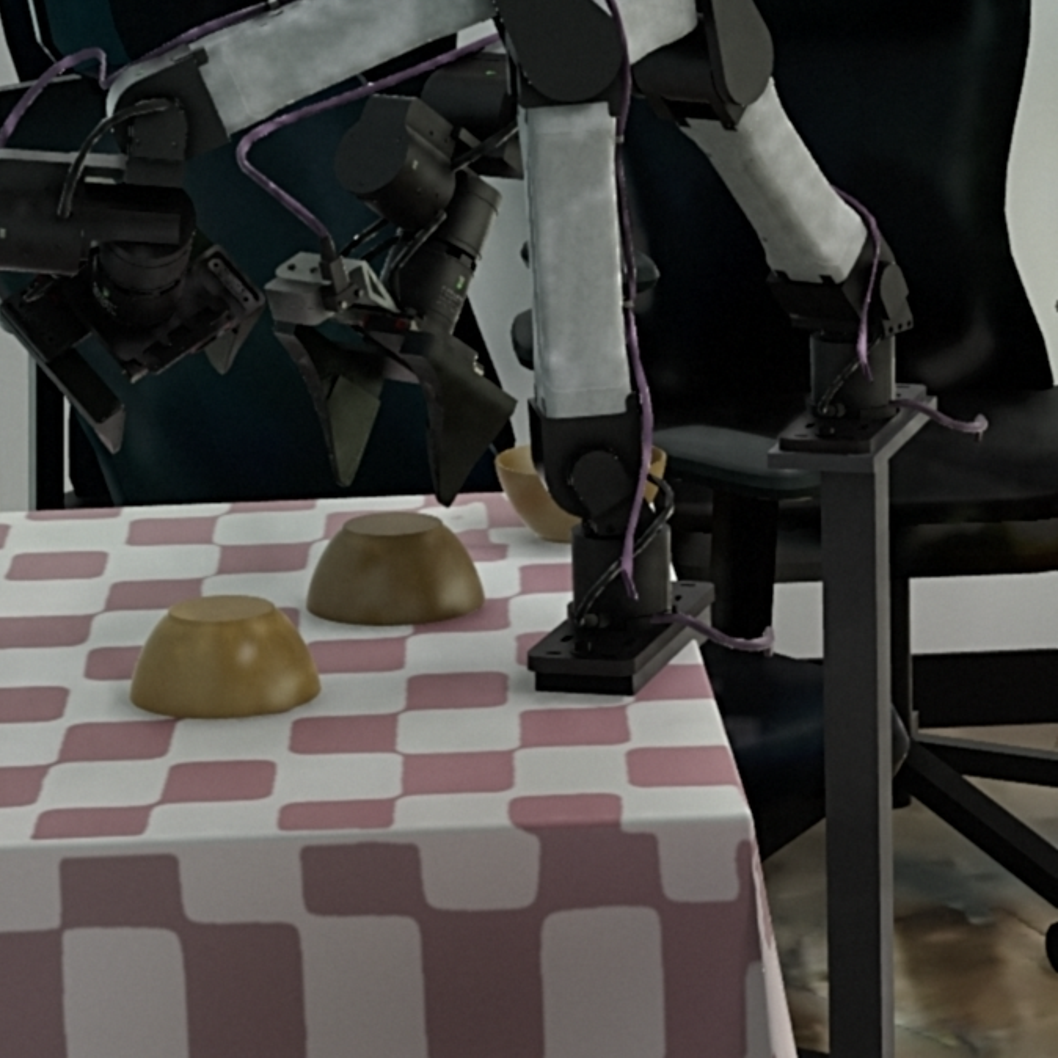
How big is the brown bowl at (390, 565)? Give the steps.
Physical size ≈ 10.7 cm
Edge pixels: (313, 569), (476, 569)
Size in the image = 476 - 313 = 163 px
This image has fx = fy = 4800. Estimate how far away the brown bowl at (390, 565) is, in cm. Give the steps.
Distance = focal length × physical size / size in the image = 4800 × 10.7 / 163 = 315.1 cm
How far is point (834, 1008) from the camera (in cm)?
368.5
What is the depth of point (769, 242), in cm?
349.8
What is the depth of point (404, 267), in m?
3.12
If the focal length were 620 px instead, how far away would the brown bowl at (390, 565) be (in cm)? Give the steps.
Distance = focal length × physical size / size in the image = 620 × 10.7 / 163 = 40.7 cm
